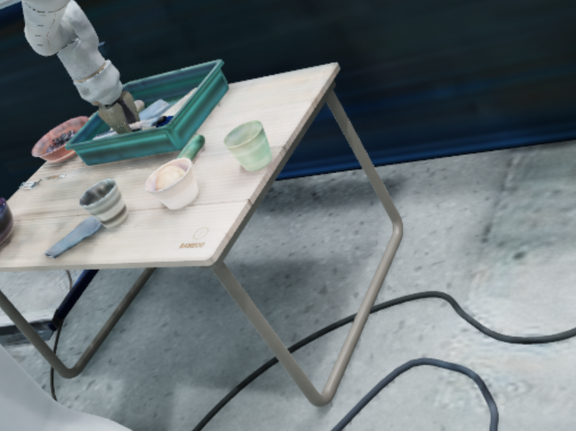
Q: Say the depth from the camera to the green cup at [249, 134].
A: 1.4 m
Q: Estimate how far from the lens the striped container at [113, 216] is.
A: 1.4 m
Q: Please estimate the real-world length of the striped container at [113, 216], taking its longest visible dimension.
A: 0.1 m
